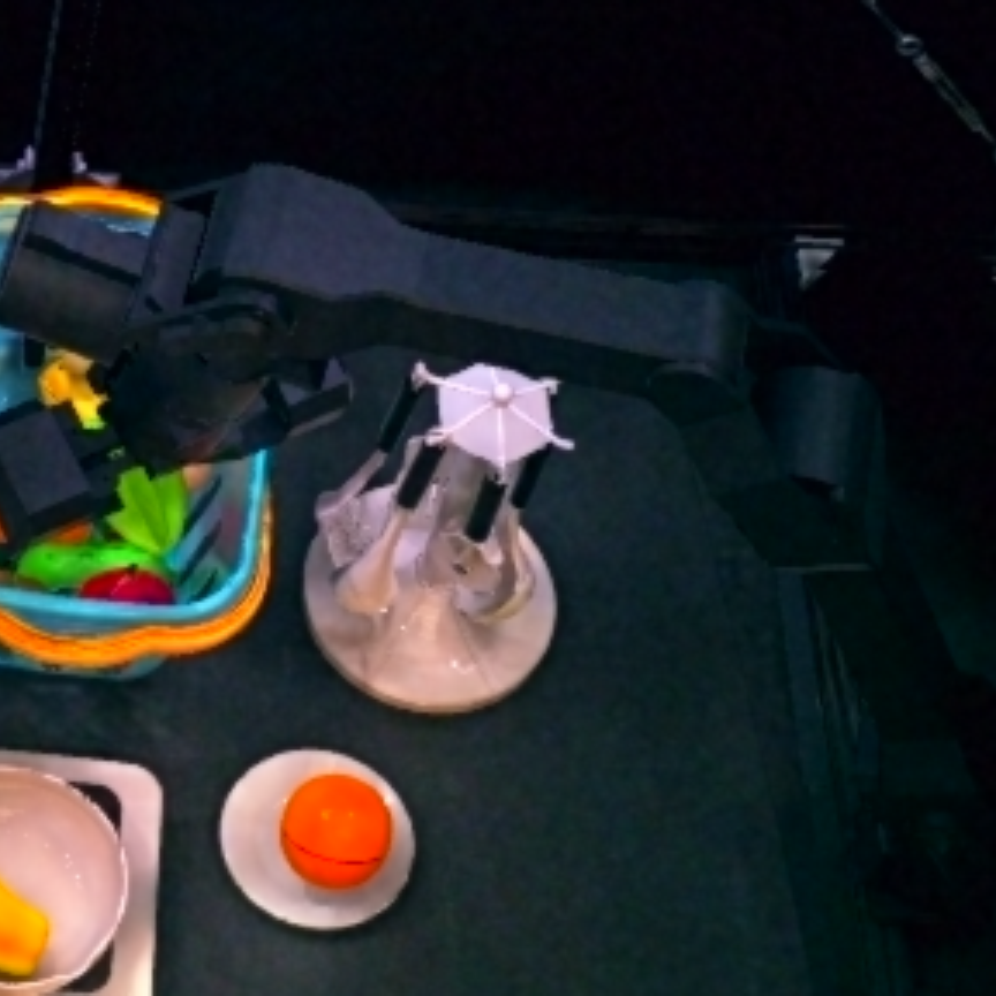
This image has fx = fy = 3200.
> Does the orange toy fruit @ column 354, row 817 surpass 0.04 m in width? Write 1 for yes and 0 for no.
1
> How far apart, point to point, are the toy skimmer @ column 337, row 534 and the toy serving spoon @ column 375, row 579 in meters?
Roughly 0.05 m.
